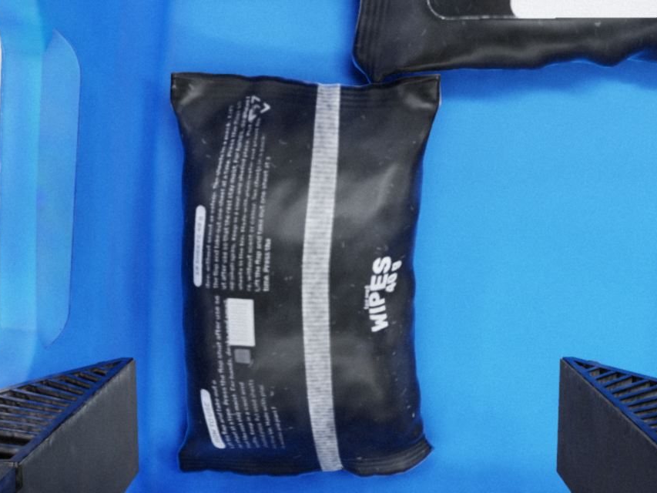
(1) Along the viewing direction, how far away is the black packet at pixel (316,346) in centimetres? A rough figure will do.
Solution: 23 centimeters
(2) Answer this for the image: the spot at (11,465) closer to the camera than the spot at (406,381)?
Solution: Yes
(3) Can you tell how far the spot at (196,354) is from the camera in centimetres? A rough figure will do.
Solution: 24 centimeters
